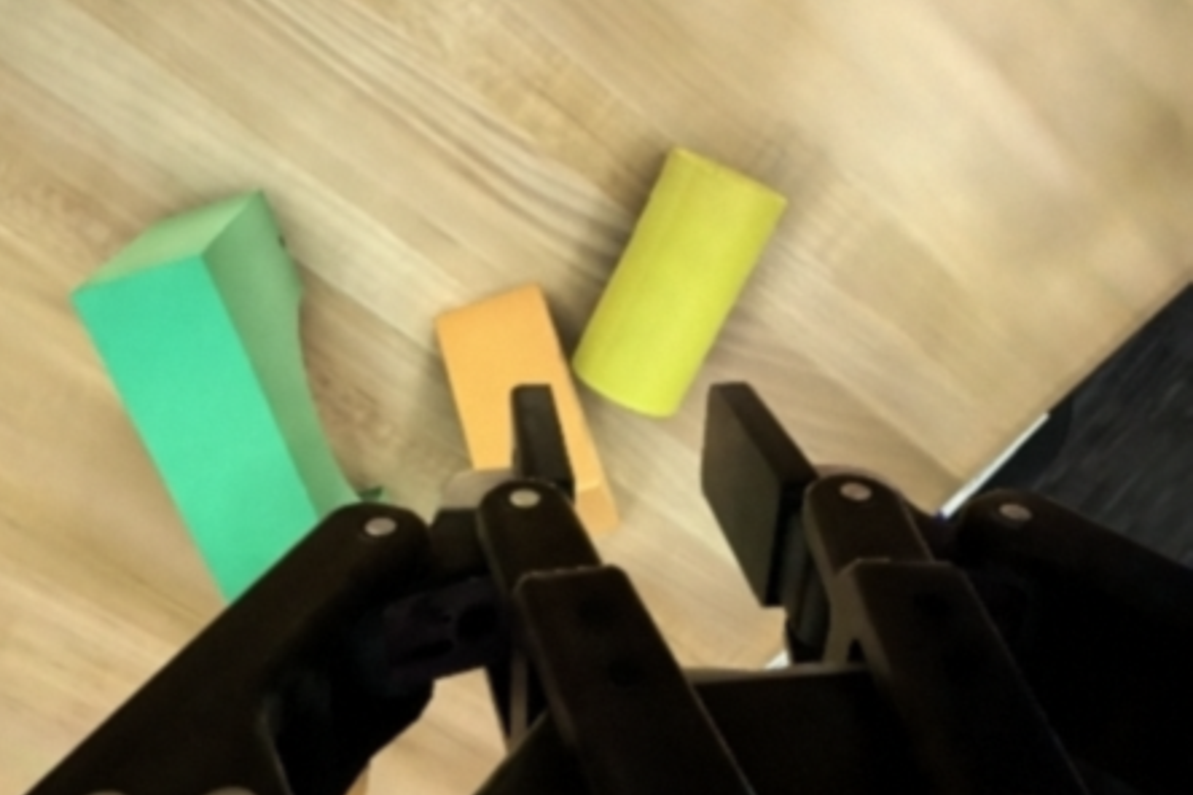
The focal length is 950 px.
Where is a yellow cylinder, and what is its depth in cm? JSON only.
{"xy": [665, 261], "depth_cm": 28.1}
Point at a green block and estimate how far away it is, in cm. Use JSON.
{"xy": [213, 320], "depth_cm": 24.2}
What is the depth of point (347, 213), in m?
0.307
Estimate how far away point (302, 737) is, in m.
0.100
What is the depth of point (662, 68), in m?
0.291
